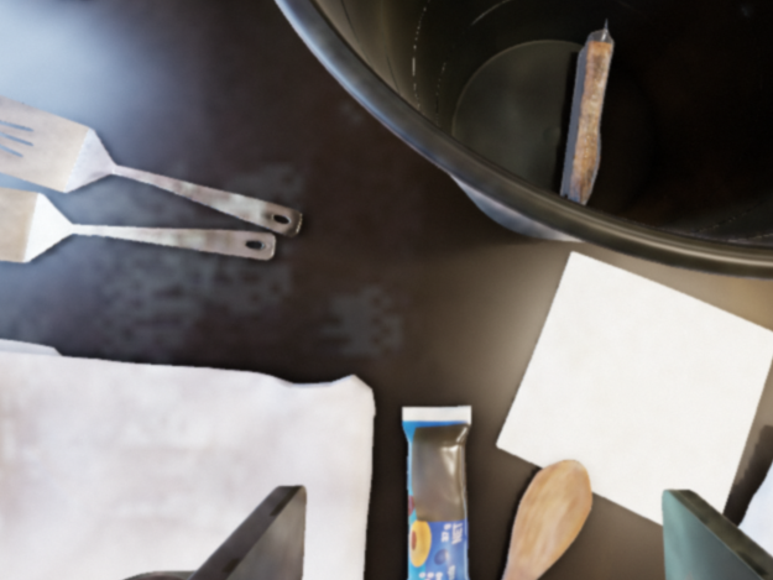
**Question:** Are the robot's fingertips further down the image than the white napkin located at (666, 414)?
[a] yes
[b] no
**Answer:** [a]

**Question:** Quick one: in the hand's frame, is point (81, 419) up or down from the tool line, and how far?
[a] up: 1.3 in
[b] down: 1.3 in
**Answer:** [b]

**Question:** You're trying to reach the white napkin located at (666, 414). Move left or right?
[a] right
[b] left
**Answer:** [a]

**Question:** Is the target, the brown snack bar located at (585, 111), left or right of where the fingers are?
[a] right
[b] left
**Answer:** [a]

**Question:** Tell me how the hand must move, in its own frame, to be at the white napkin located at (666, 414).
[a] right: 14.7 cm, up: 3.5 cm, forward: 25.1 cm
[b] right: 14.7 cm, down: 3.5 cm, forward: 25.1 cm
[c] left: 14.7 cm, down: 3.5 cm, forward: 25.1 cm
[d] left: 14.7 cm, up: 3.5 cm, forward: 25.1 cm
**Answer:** [b]

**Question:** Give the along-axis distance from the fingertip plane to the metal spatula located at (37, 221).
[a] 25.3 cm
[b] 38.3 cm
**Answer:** [a]

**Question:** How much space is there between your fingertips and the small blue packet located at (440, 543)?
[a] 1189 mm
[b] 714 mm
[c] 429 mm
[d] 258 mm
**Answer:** [d]

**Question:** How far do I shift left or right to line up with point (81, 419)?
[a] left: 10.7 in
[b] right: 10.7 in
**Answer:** [a]

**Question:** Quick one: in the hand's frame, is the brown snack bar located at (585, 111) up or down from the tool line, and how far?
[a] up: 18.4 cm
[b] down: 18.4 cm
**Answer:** [a]

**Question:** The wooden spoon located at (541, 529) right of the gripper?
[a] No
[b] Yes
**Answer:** [b]

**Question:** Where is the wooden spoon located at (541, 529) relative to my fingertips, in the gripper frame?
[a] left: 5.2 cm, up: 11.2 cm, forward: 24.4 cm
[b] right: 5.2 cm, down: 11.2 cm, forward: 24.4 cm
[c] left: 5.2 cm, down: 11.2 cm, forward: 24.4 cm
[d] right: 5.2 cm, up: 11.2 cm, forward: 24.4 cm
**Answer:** [b]

